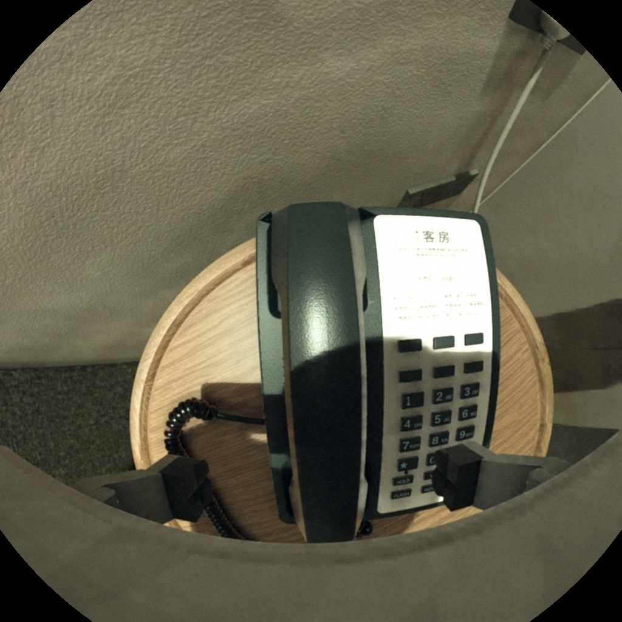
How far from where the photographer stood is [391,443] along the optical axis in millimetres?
139

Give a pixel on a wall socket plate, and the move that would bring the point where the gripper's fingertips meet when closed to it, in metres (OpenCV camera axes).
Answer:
(436, 191), offset (0.213, -0.263, 0.310)

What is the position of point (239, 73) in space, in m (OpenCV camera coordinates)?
(-0.040, -0.132, 0.100)

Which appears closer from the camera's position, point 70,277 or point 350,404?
point 350,404

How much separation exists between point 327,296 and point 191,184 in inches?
6.07

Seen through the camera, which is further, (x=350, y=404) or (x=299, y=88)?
(x=299, y=88)

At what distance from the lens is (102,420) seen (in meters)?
0.375

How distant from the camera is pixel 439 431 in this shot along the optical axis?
0.454 feet

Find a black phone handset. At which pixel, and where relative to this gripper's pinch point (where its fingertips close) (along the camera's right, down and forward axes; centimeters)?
[319,371], offset (0.0, -3.4, 2.2)

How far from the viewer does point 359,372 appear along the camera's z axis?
99 millimetres

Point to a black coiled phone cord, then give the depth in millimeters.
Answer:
(189, 404), 166 millimeters

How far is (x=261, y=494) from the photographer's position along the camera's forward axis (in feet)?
0.559

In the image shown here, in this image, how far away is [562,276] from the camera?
436 mm

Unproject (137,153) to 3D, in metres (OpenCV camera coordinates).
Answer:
(-0.108, -0.098, 0.118)

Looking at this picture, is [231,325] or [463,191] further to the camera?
[463,191]

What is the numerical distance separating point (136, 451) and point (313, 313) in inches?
8.11

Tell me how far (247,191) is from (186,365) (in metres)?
0.160

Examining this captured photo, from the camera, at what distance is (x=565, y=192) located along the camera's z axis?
0.332 metres

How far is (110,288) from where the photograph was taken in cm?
23.9

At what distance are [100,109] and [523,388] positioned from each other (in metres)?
0.360

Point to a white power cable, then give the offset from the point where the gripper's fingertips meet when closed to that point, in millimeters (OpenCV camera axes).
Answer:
(491, 160), offset (212, -237, 149)
